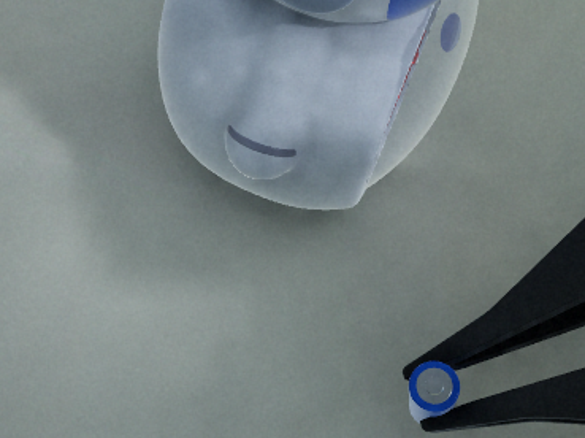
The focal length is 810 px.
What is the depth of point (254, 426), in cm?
29.8
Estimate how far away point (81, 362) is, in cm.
30.5
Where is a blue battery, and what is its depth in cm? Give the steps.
Location: (427, 381)
Endpoints: (434, 360), (434, 415)
Size in pixels = 415 - 360 = 55 px
Real size ≈ 1.5 cm
Distance from the camera = focal length × real size / size in pixels = 810 × 1.5 / 55 = 22.1 cm
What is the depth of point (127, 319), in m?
0.31
